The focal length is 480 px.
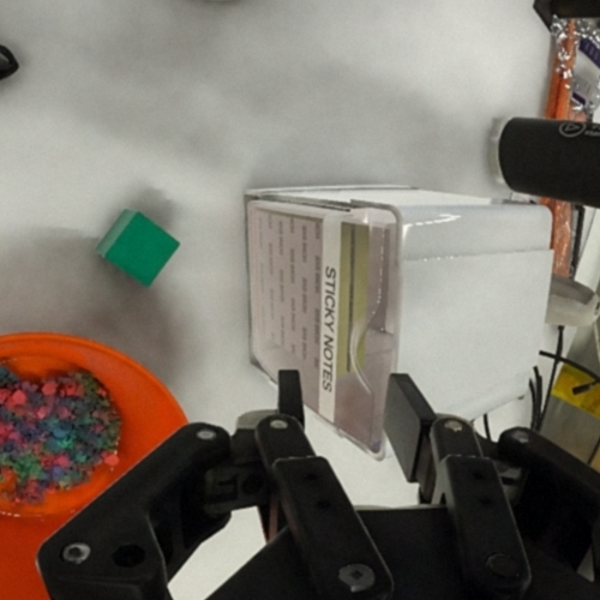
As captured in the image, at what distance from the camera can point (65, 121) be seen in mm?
224

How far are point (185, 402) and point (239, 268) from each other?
0.308ft

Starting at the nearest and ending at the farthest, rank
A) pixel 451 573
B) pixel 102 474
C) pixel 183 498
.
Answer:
pixel 451 573 < pixel 183 498 < pixel 102 474

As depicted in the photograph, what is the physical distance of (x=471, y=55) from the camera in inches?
14.53

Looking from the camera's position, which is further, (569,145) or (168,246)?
(569,145)

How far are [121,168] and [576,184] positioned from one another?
1.077 feet

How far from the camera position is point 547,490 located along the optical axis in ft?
0.365

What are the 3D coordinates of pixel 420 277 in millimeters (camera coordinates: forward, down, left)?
(191, -10, -49)

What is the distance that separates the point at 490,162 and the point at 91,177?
329 millimetres

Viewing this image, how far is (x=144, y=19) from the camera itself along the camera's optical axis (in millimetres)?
231

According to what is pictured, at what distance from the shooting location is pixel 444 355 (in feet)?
0.699

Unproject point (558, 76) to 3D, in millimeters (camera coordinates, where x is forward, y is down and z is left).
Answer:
(430, -248, -272)

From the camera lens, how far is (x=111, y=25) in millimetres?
222

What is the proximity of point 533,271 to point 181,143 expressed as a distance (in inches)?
8.07

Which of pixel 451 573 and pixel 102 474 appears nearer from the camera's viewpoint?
pixel 451 573

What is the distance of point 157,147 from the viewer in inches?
10.05

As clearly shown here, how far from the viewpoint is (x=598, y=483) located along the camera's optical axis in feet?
0.312
